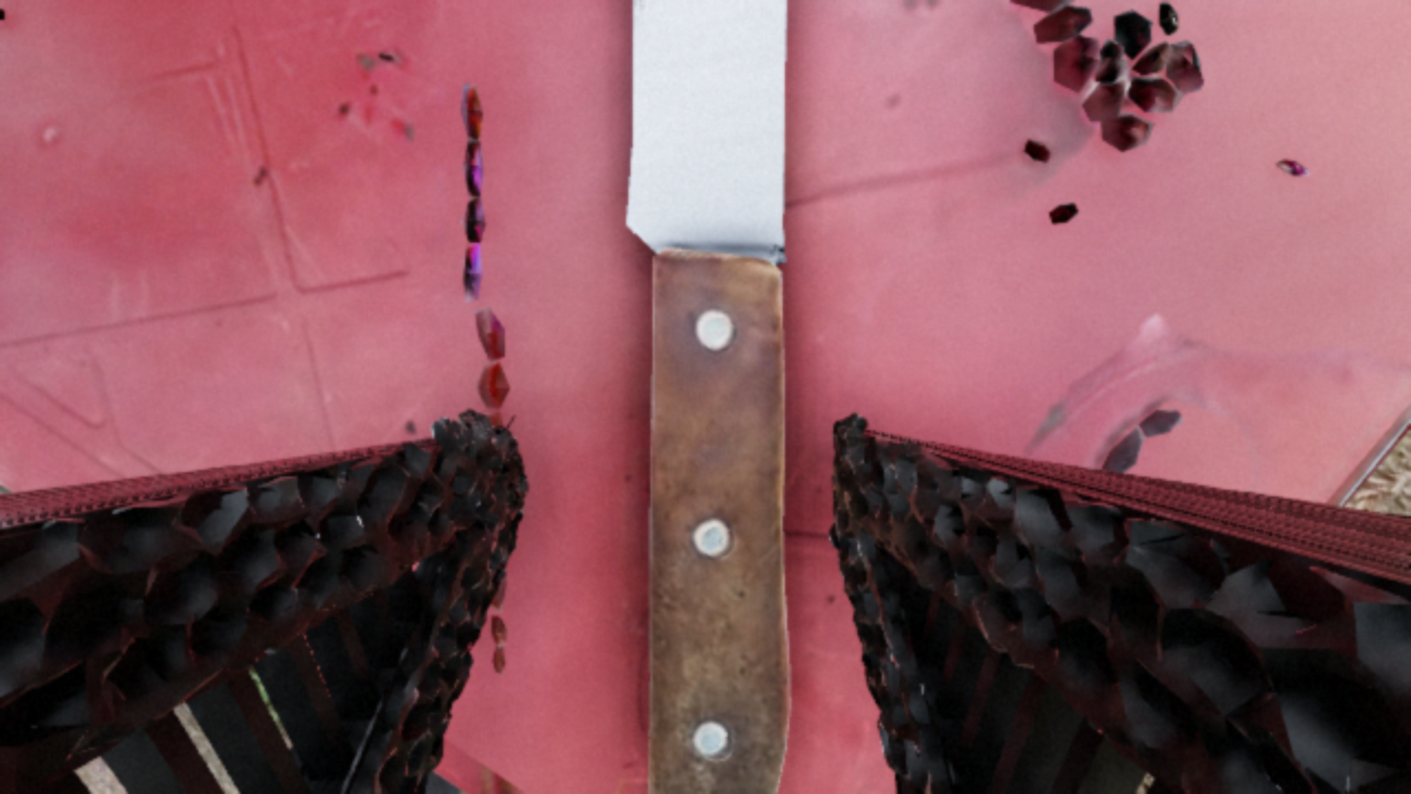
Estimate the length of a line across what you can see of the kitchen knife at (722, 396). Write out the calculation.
Actual size ≈ 2.3 cm
Opposite edges: (652, 397), (784, 396)
Size in the image = √((784 − 652)² + (397 − 396)²) = 132 px
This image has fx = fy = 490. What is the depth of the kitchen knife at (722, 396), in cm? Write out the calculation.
Depth = focal length × actual size / size in the image = 490 × 2.3 / 132 = 8.5 cm
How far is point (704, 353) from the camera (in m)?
0.086
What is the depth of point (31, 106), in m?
0.099
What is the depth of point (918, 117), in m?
0.095
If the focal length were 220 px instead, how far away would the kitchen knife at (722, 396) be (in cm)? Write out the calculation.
Depth = focal length × actual size / size in the image = 220 × 2.3 / 132 = 3.8 cm
